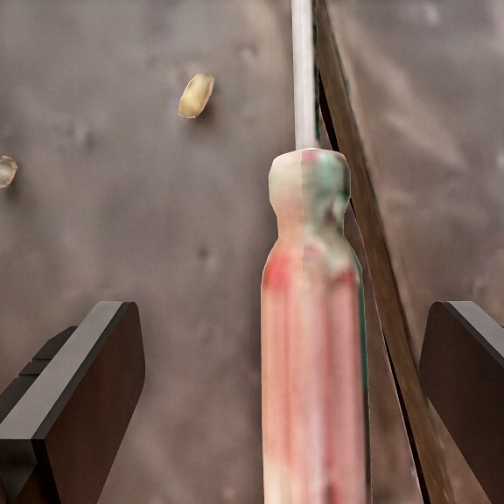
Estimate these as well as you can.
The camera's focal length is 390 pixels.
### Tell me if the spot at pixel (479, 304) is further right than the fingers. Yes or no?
Yes

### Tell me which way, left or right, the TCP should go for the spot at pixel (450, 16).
With respect to the fingers, the spot at pixel (450, 16) is located on the right.

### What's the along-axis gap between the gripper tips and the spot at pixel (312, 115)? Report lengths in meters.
The forward offset of the spot at pixel (312, 115) from the gripper's fingertips along the tool axis is 0.021 m.

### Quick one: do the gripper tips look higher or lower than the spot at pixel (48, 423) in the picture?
In the picture, the gripper tips appear higher than the spot at pixel (48, 423).

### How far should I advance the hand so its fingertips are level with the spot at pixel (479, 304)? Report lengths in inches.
The forward distance from the fingertips along the gripper's axis to the spot at pixel (479, 304) is 0.7 in.

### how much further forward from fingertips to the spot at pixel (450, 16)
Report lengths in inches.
The forward offset of the spot at pixel (450, 16) from the gripper's fingertips along the tool axis is 1.9 in.

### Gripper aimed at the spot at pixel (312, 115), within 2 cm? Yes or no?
No

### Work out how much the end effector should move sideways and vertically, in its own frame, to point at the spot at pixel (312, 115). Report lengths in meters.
To line the gripper up with the spot at pixel (312, 115) in its own frame, it should move 0.007 m right and 0.046 m up.

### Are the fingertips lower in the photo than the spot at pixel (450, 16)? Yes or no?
Yes.

